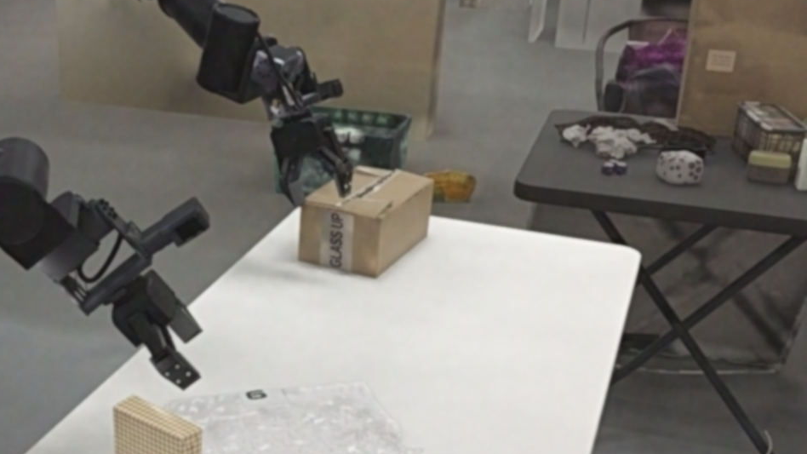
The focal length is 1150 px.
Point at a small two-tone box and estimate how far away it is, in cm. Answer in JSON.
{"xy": [765, 169], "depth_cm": 246.8}
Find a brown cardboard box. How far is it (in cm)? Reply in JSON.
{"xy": [387, 219], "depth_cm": 177.5}
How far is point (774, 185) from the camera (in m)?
2.479
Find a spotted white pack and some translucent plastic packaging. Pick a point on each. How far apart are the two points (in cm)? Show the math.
Spotted white pack: at (675, 173), depth ≈ 244.9 cm
Translucent plastic packaging: at (355, 436), depth ≈ 135.8 cm
Gap across the image ≈ 88.2 cm
Depth gap = 244.9 - 135.8 = 109.1 cm
Total distance = √(gap across the image² + depth gap²) = √(88.2² + 109.1²) = 140.3 cm
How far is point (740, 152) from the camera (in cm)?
263.6
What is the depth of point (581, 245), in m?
1.950
